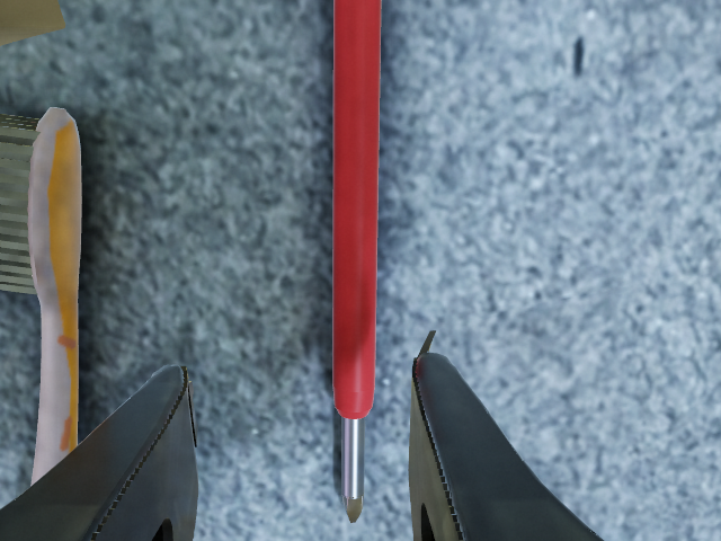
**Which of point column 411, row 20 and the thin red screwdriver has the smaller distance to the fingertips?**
the thin red screwdriver

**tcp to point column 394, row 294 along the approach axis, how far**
1.0 inches

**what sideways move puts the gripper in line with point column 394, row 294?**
right: 0.5 inches

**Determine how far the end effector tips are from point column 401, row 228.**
1.3 inches

